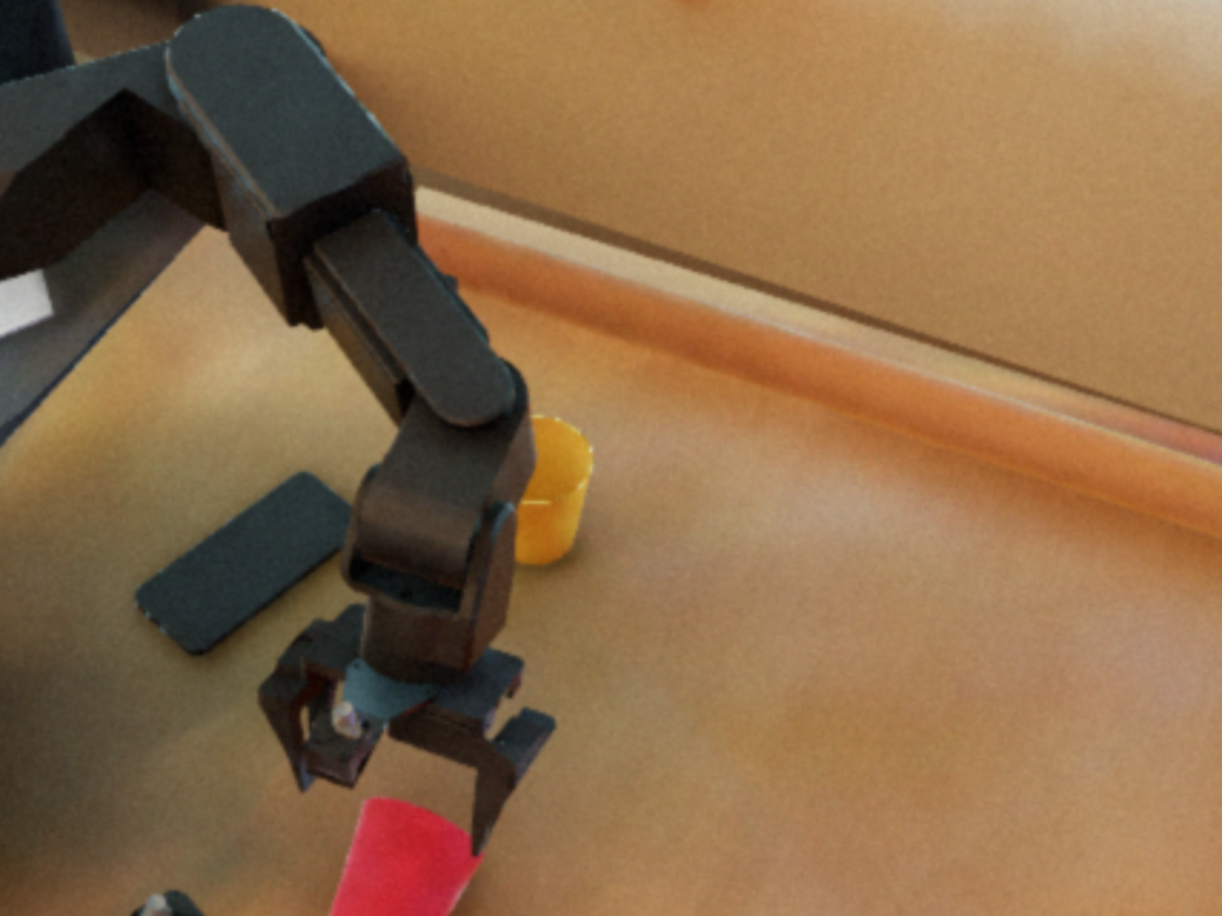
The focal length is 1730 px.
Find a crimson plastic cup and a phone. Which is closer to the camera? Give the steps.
Crimson plastic cup: pixel (393, 840), depth ≈ 97.1 cm
Phone: pixel (273, 539), depth ≈ 120.3 cm
Compare the depths: 97.1 < 120.3
Closer: crimson plastic cup
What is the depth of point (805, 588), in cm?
116.6
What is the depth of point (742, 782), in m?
1.065
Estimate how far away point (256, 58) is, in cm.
97.1
